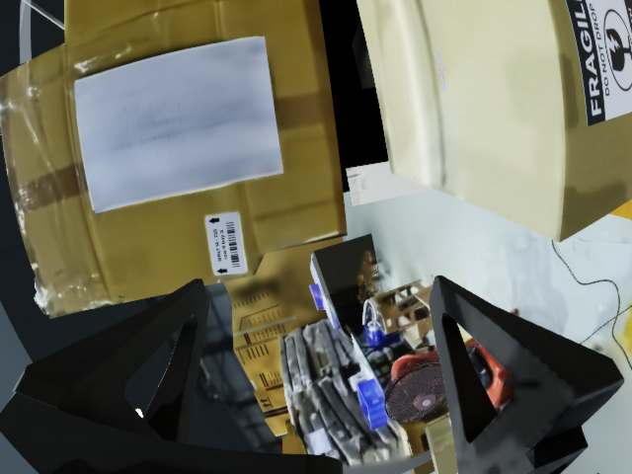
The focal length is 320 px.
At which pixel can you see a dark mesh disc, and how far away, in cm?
(419, 396), 142.4 cm

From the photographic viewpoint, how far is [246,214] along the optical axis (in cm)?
44.8

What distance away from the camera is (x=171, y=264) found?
0.44 metres

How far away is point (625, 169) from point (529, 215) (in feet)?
0.36

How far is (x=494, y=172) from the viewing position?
0.676 ft

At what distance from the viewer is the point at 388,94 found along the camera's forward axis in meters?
0.32

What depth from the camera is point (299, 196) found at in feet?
1.50

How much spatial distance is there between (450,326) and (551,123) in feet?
0.45

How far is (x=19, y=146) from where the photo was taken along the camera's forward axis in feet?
1.10

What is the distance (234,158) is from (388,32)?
262mm

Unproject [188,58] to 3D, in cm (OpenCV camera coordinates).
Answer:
(-18.1, -25.2, 37.5)

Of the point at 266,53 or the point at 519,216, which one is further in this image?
the point at 266,53

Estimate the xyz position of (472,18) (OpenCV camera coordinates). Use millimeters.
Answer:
(107, -150, 163)

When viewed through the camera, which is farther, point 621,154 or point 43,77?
point 43,77

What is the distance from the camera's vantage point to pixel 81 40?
32.4 centimetres

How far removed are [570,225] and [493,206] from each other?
6.8cm

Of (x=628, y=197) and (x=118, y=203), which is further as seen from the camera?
(x=118, y=203)

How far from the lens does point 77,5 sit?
30.3 cm
